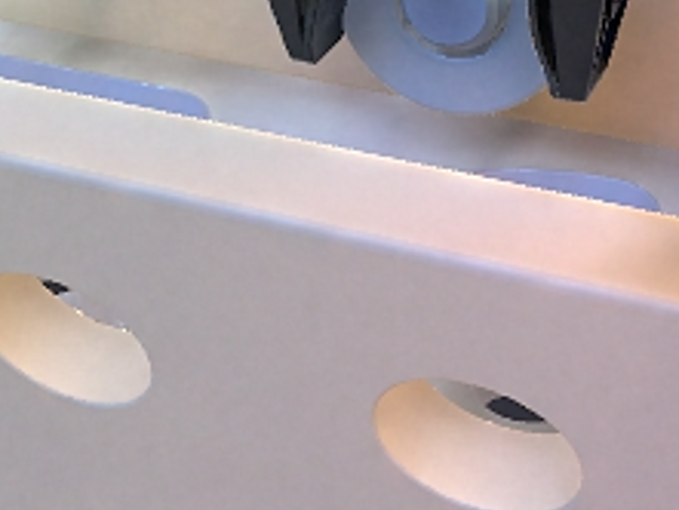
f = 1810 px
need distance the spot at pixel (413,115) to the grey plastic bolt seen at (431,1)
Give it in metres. 0.044 m.
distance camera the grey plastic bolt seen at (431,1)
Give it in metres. 0.233 m.
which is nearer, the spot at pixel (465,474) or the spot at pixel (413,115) The spot at pixel (465,474).
